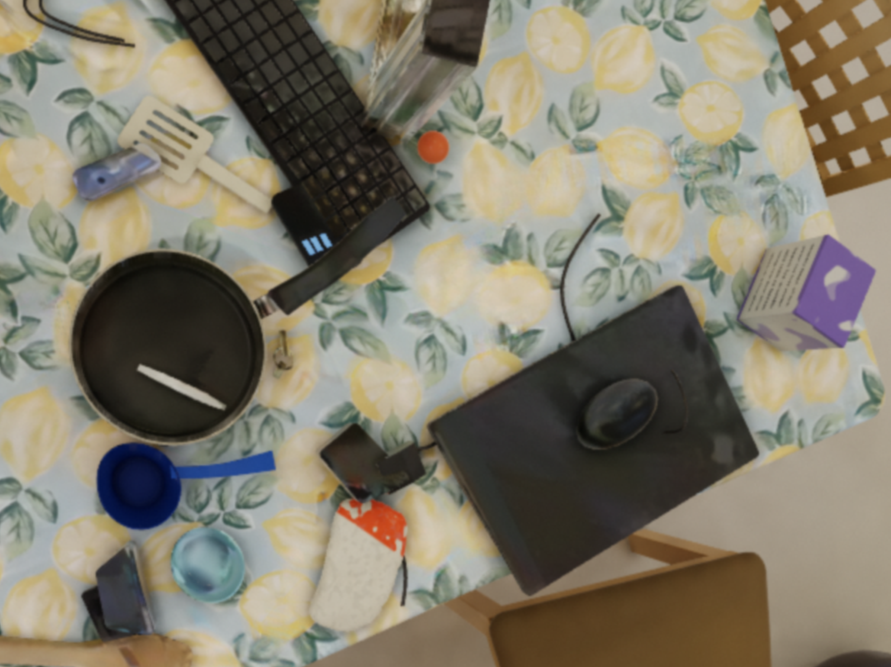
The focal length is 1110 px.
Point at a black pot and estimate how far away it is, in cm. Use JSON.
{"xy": [173, 319], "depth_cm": 113.5}
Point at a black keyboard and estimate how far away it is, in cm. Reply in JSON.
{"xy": [279, 70], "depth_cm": 113.9}
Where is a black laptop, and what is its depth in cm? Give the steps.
Position in the image: (542, 461)
Edge pixels: (475, 511), (721, 370)
Apparent size = sqrt((721 - 475)^2 + (511 - 370)^2) = 284 px
True size ≈ 33.5 cm
Distance = focal length * true size / apparent size = 1110 * 33.5 / 284 = 130.9 cm
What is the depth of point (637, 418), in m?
1.235
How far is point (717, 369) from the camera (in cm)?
129.4
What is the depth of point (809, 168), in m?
1.334
